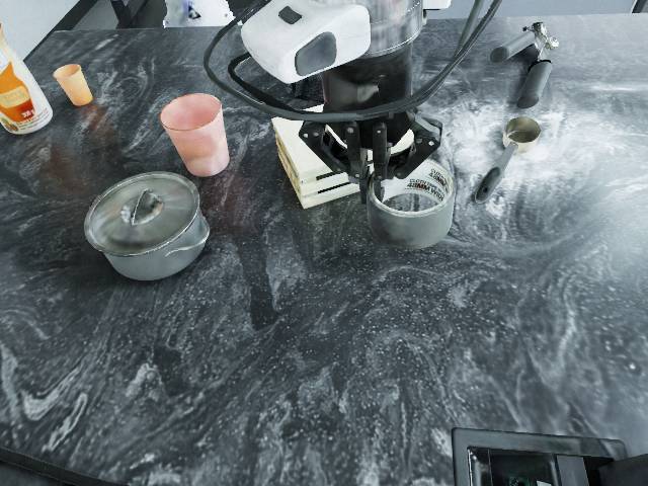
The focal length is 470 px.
Measured from the camera, the measuring scoop at (525,130) is 603mm away.
The estimated depth of the small orange cup at (78,95) from the camera is 733mm.
Of the two, the large pinkish-red cup at (192,144) and the spot at pixel (596,323), the farther is the large pinkish-red cup at (192,144).
